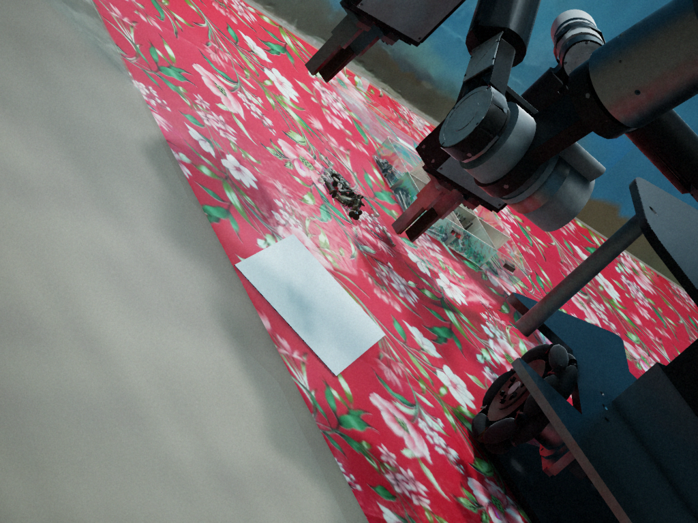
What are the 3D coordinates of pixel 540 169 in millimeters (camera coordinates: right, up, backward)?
(186, 90, -1933)

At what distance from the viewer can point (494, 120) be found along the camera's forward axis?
1.906 metres

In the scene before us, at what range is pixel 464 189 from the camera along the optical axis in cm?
235.7

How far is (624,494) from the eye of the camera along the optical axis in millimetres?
1945

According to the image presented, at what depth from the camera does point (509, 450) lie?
2.162 meters

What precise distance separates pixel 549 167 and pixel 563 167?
0.017 metres

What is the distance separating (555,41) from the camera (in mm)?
2348

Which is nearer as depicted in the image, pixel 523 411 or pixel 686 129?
pixel 523 411

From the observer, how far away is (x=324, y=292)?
209.6 centimetres

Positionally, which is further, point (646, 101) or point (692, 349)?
point (692, 349)

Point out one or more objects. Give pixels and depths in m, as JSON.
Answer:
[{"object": "white paper sheet", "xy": [341, 342], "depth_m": 2.024}]

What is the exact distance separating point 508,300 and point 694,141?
0.375 metres

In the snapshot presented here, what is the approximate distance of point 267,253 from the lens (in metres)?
2.048

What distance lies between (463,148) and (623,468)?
14.54 inches

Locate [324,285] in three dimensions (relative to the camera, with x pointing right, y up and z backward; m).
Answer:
(-0.026, -0.026, -2.112)

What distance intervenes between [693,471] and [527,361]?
21.3cm

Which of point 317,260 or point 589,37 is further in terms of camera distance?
point 589,37

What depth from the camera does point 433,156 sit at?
7.594 feet
